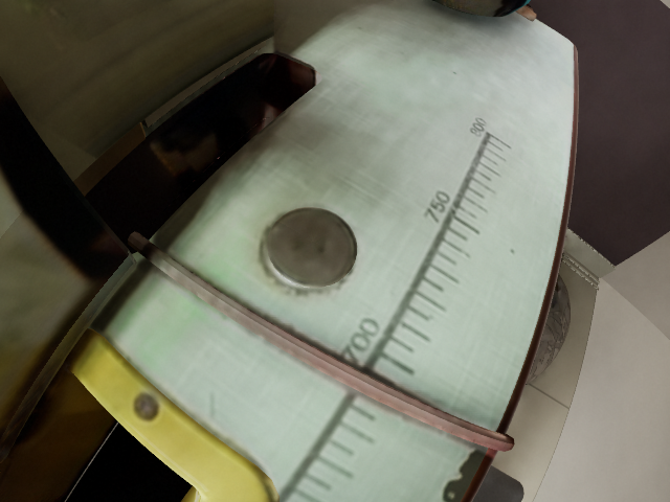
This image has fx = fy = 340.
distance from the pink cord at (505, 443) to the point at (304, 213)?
8.2 centimetres
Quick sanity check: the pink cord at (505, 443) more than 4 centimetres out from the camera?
yes
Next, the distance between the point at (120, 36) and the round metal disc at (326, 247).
7.8 centimetres
